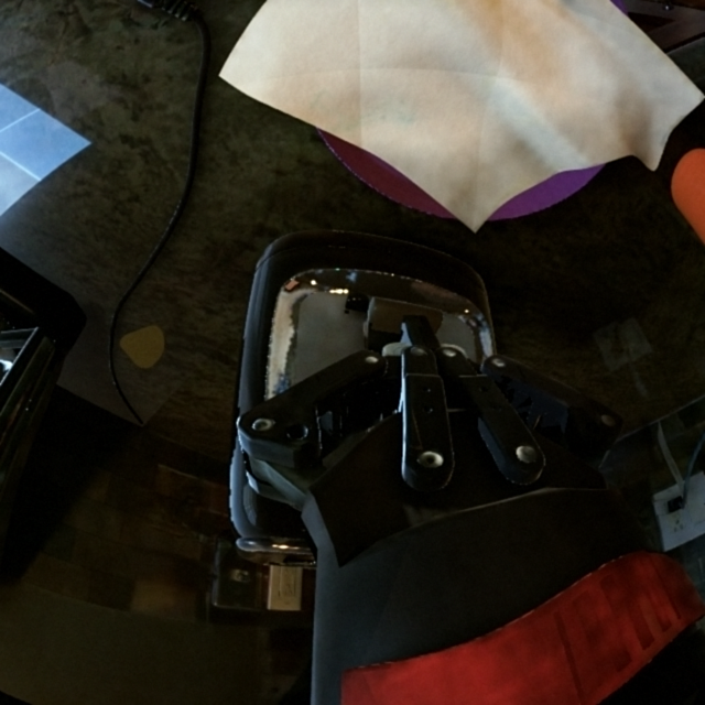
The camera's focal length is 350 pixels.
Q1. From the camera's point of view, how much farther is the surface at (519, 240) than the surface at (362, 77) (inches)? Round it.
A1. approx. 4 inches

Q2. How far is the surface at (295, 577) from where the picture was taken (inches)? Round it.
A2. approx. 21 inches

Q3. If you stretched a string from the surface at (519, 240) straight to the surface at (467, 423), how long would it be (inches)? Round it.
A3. approx. 7 inches

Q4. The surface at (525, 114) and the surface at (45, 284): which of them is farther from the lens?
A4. the surface at (45, 284)

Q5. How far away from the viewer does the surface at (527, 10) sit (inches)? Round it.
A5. approx. 3 inches

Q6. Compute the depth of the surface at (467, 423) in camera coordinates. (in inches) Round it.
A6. approx. 4 inches

